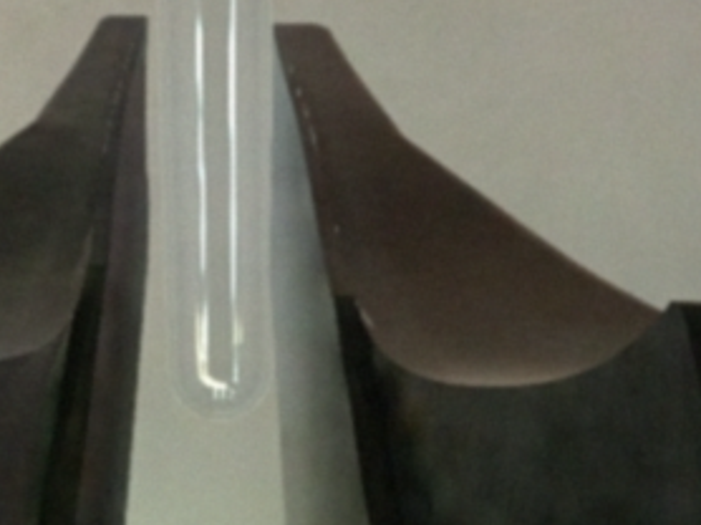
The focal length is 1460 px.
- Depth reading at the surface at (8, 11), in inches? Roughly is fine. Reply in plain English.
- Estimated at 12 inches.
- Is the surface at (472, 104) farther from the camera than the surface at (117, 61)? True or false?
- True
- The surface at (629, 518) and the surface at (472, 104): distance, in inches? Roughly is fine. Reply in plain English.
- About 11 inches apart.
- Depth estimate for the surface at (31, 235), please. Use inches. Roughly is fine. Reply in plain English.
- About 3 inches.
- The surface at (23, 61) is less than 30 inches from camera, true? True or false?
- True
